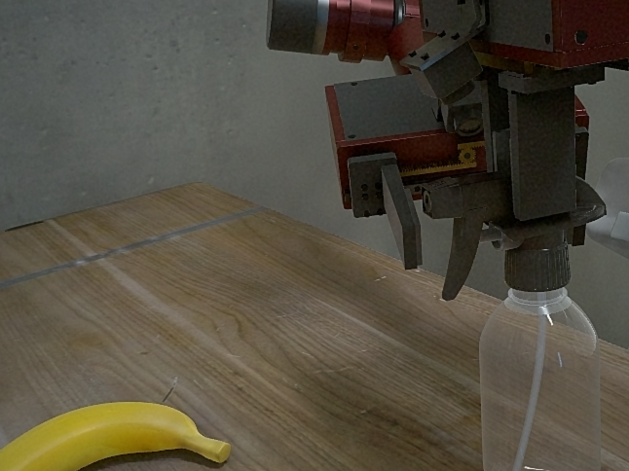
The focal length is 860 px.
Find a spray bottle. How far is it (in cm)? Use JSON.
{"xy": [552, 447], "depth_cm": 42.7}
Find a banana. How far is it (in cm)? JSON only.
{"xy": [45, 463], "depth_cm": 52.1}
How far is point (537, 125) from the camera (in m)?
0.383
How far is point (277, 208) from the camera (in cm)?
134.1
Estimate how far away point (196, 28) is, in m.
1.206
